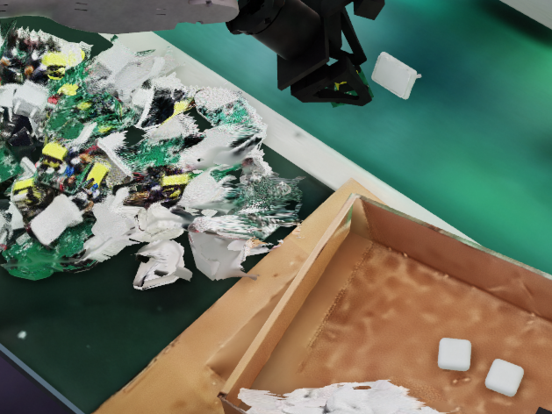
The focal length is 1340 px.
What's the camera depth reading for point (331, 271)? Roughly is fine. roughly 133 centimetres
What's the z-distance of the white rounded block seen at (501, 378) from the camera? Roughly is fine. roughly 124 centimetres
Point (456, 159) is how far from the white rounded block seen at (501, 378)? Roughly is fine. roughly 27 centimetres
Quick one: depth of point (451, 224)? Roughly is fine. roughly 136 centimetres
